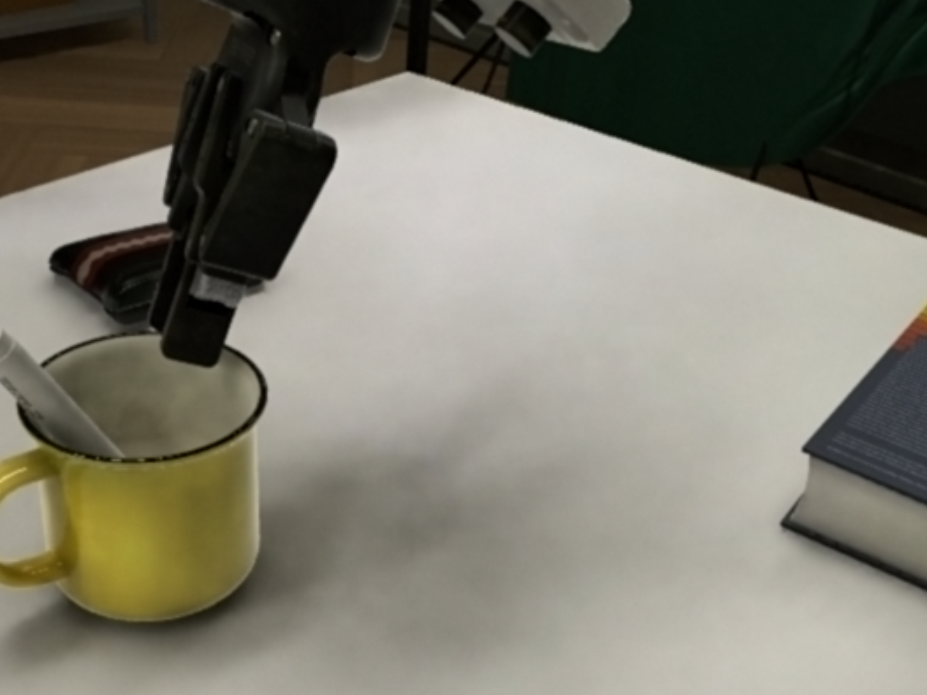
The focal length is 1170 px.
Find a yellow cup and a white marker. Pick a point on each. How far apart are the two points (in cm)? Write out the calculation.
Yellow cup: at (169, 535), depth ≈ 45.3 cm
White marker: at (18, 370), depth ≈ 42.2 cm
Offset across the image ≈ 7.9 cm
Depth offset = 45.3 - 42.2 = 3.1 cm
Straight-line distance = √(offset across the image² + depth offset²) = √(7.9² + 3.1²) = 8.5 cm
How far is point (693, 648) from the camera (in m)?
0.493
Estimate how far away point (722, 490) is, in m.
0.590
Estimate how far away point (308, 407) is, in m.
0.623
